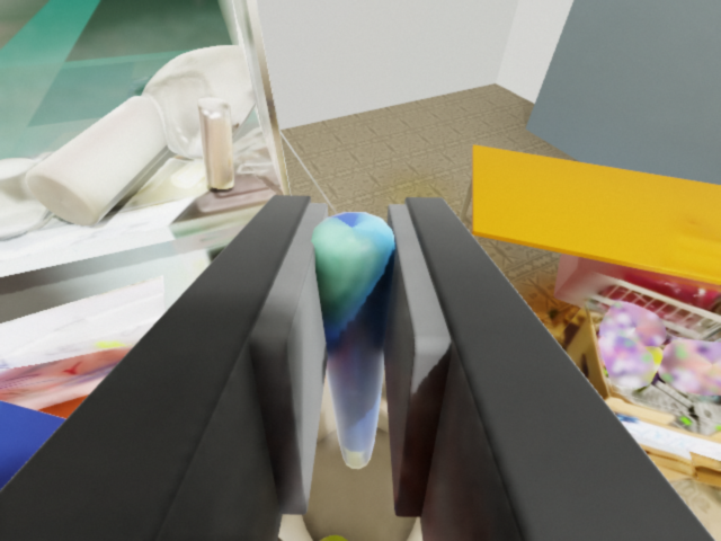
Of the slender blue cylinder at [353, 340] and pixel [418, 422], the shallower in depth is pixel [418, 422].
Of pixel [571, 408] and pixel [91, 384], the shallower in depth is pixel [571, 408].
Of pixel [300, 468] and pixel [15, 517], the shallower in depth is pixel [15, 517].
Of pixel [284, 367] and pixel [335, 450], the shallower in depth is pixel [284, 367].
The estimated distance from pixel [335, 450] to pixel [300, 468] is 7.7 in.
